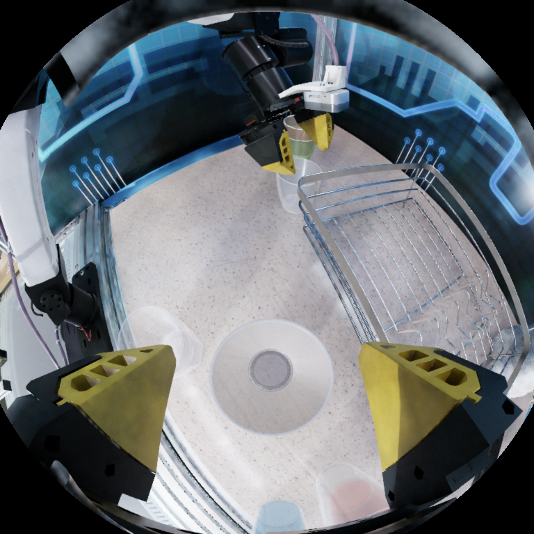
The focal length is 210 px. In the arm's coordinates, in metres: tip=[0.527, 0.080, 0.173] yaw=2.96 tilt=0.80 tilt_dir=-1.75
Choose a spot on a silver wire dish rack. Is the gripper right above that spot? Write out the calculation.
Silver wire dish rack: at (333, 245)
Going straight down, the gripper lands at: (268, 360)
Offset right in the picture ≈ 0.069 m
Offset up in the picture ≈ 0.106 m
Picture right, in the arm's axes = (cos(yaw), sin(yaw)) = (cos(2.96), sin(2.96)) = (-0.984, 0.181)
Picture up, in the arm's axes = (-sin(yaw), cos(yaw)) = (-0.181, -0.984)
Move = offset right × picture right + offset up × picture up = 0.069 × (-0.984, 0.181) + 0.106 × (-0.181, -0.984) = (-0.087, -0.092) m
Goal = tip + move = (0.527, 0.080) + (-0.087, -0.092) = (0.440, -0.012) m
Length of the move = √((-0.087)² + (-0.092)²) = 0.127 m
Lined up (within 0.02 m)? 0.127 ≥ 0.02, so no
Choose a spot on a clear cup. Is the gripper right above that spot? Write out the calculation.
Clear cup: at (247, 364)
Going straight down, the gripper lands at: (268, 360)
Offset right in the picture ≈ -0.025 m
Offset up in the picture ≈ -0.006 m
Picture right, in the arm's axes = (cos(yaw), sin(yaw)) = (cos(2.96), sin(2.96)) = (-0.984, 0.181)
Picture up, in the arm's axes = (-sin(yaw), cos(yaw)) = (-0.181, -0.984)
Move = offset right × picture right + offset up × picture up = -0.025 × (-0.984, 0.181) + (-0.006) × (-0.181, -0.984) = (0.026, 0.001) m
Goal = tip + move = (0.527, 0.080) + (0.026, 0.001) = (0.553, 0.081) m
Length of the move = √(0.026² + 0.001²) = 0.026 m
Lined up (within 0.02 m)? 0.026 ≥ 0.02, so no
